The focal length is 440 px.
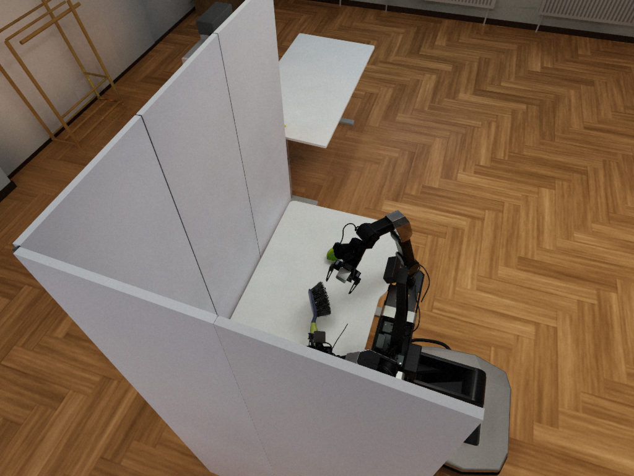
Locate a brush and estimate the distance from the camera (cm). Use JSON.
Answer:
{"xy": [321, 292], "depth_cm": 178.6}

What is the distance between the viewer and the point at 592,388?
234.9 cm

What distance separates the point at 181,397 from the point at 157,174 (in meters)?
0.57

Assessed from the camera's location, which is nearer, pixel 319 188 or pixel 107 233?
pixel 107 233

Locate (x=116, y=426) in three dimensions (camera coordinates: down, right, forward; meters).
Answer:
(0.959, -1.025, 2.257)

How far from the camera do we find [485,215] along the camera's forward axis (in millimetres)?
3128

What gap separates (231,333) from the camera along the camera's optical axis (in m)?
0.68

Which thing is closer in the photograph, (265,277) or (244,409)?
(244,409)

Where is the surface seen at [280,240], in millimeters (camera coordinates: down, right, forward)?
(13, -174, 2121)

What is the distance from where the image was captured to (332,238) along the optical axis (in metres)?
2.12

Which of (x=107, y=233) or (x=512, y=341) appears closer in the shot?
(x=107, y=233)

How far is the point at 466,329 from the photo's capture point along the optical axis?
8.443 feet

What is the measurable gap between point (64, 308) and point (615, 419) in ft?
8.39

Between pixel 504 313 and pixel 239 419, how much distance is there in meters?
2.03

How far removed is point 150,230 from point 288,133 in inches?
63.71

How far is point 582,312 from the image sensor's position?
263.6cm

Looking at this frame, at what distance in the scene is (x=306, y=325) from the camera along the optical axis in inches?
72.35

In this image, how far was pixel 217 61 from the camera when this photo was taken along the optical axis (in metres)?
1.28
